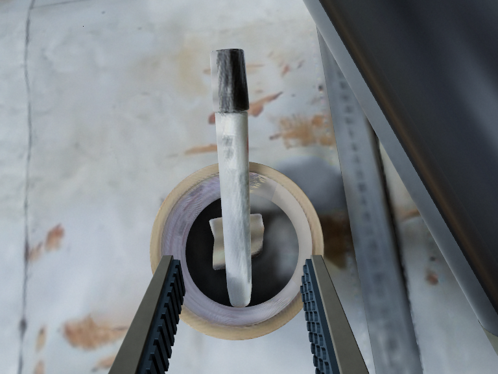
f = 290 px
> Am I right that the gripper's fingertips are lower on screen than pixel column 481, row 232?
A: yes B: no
A
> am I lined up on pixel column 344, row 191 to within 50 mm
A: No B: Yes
A
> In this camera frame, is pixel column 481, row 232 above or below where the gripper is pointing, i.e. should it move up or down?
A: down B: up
B
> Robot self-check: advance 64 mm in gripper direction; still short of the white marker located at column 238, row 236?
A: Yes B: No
B
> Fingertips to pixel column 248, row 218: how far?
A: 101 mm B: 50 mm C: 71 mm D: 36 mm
D
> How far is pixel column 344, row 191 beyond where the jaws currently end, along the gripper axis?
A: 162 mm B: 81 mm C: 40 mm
B
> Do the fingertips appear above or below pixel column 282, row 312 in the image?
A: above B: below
A
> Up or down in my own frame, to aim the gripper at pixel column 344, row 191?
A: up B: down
B
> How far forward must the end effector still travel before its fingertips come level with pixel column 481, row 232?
8 mm.
